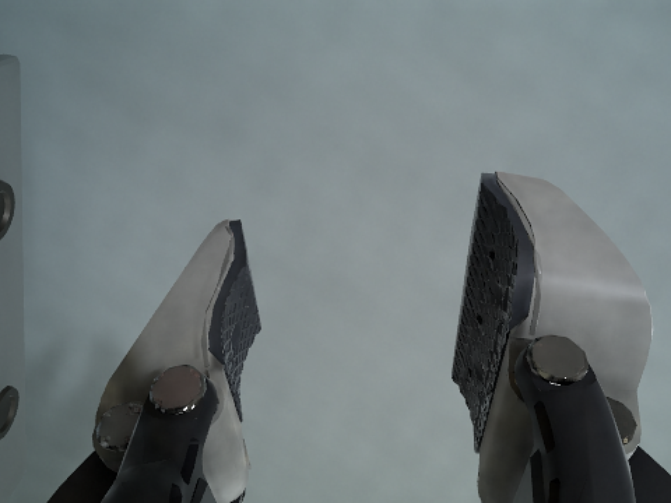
A string stretched from the spot at pixel <318, 220> to the spot at pixel <270, 369> would measure 9 inches.
In camera coordinates, the spot at pixel <270, 369> has a depth of 34 inches.
Looking through the camera, the spot at pixel <70, 120> is about 29 inches away.
In the comparison between the spot at pixel <109, 220> and the spot at pixel <565, 206>, the closer to the camera is the spot at pixel <565, 206>.
